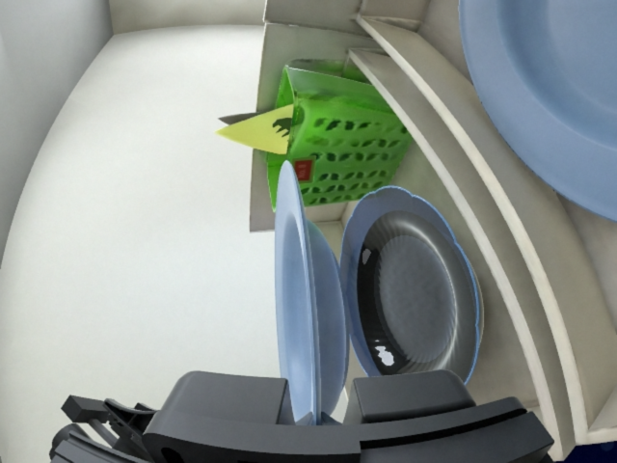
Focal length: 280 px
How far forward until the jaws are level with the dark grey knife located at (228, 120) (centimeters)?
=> 24.1 cm
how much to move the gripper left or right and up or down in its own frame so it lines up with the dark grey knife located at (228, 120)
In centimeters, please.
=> left 10.9 cm, up 19.1 cm
